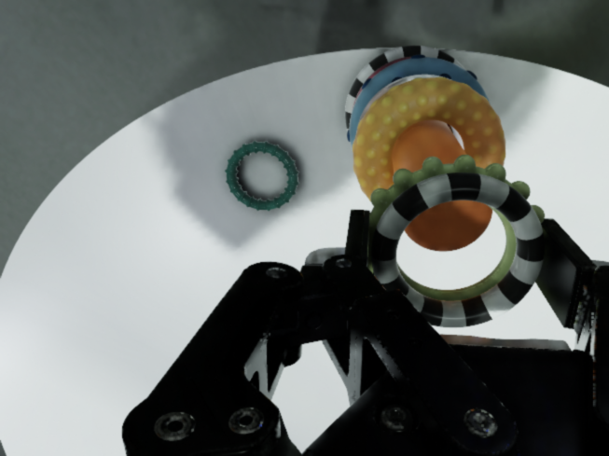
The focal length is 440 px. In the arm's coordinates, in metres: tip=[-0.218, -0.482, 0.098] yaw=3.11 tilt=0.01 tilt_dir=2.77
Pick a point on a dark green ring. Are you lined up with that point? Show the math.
Dark green ring: at (257, 147)
Going straight down, the gripper lands at: (442, 220)
Offset right in the image ≈ -0.122 m
Offset up in the image ≈ -0.024 m (as if seen from straight overhead; perspective puts the point's pixel above the landing spot)
Image right, in the arm's axes = (cos(yaw), sin(yaw)) = (cos(3.11), sin(3.11)) = (-1.000, 0.032)
Image up, in the arm's axes = (-sin(yaw), cos(yaw)) = (-0.032, -1.000)
Move = offset right * image right + offset up * image up = -0.122 * (-1.000, 0.032) + (-0.024) * (-0.032, -1.000) = (0.123, 0.020) m
New position = tip + move = (-0.218, -0.482) + (0.123, 0.020) = (-0.095, -0.462) m
Distance to move = sqrt(0.123^2 + 0.020^2) = 0.125 m
Lined up (within 0.02 m)? 0.125 >= 0.02, so no
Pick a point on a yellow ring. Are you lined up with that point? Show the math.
Yellow ring: at (439, 106)
Going straight down, the gripper lands at: (442, 220)
Offset right in the image ≈ 0.005 m
Offset up in the image ≈ 0.035 m
Image right, in the arm's axes = (cos(yaw), sin(yaw)) = (cos(3.11), sin(3.11)) = (-1.000, 0.032)
Image up, in the arm's axes = (-sin(yaw), cos(yaw)) = (-0.032, -1.000)
Move = offset right * image right + offset up * image up = 0.005 * (-1.000, 0.032) + 0.035 * (-0.032, -1.000) = (-0.006, -0.035) m
New position = tip + move = (-0.218, -0.482) + (-0.006, -0.035) = (-0.224, -0.517) m
Distance to move = sqrt((-0.006)^2 + (-0.035)^2) = 0.036 m
Lined up (within 0.02 m)? 0.036 >= 0.02, so no
